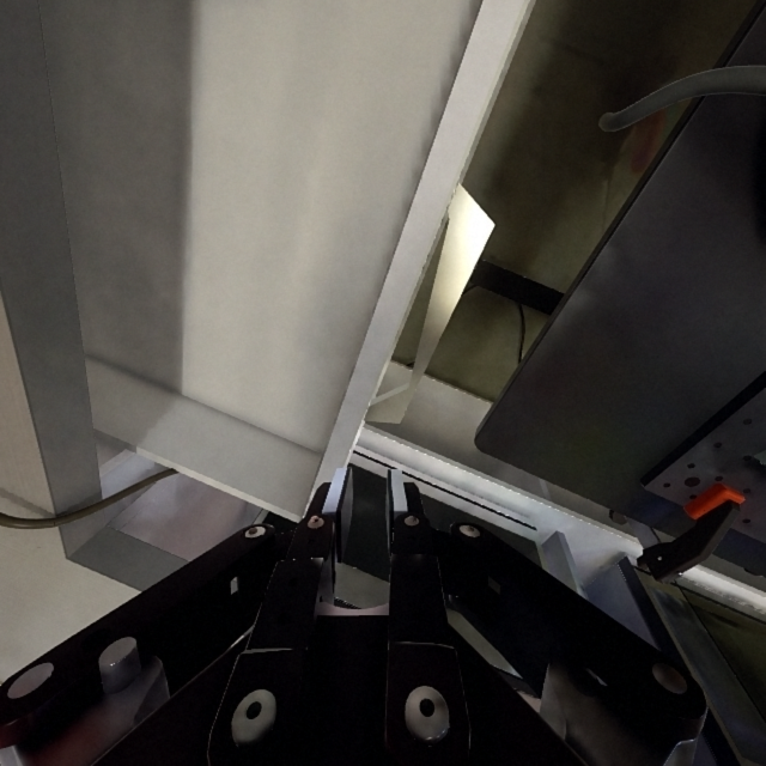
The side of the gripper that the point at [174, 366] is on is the left.
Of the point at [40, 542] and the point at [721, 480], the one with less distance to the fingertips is the point at [721, 480].
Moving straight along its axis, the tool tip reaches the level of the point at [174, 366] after 29.6 cm.
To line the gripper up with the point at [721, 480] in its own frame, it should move 29.1 cm right and 5.4 cm down.
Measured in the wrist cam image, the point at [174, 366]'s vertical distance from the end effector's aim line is 1.6 cm up.
